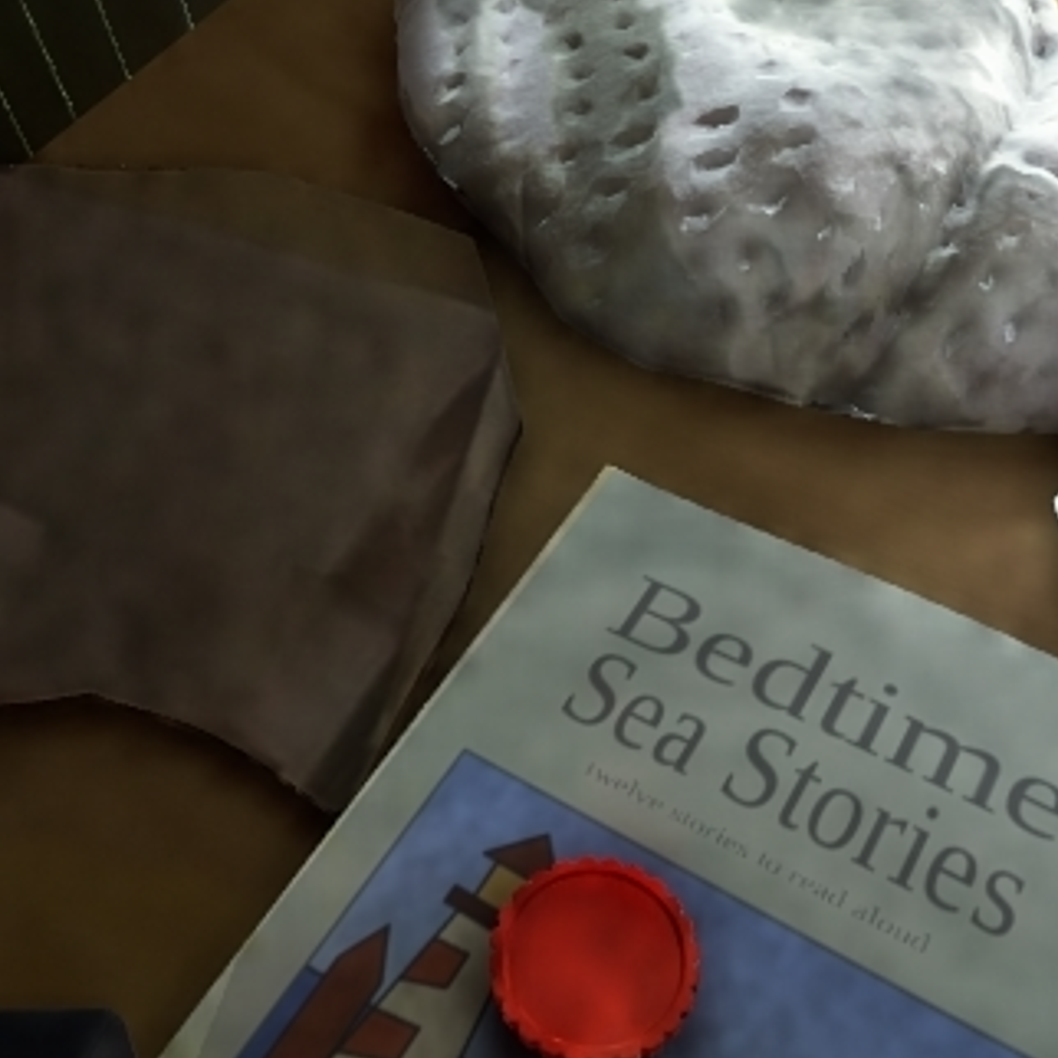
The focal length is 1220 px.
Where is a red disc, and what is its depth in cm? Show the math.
Position in the image: (579, 974)
Endpoints: (489, 966), (696, 966)
Size in the image = 696 - 489 = 207 px
True size: about 3.3 cm
Distance = focal length * true size / size in the image = 1220 * 3.3 / 207 = 19.4 cm
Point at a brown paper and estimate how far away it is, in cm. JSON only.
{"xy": [241, 563], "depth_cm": 26.3}
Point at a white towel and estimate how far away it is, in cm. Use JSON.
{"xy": [724, 67], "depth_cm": 29.0}
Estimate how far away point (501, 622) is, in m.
0.235
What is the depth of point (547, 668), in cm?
22.9
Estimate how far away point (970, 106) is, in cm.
28.0
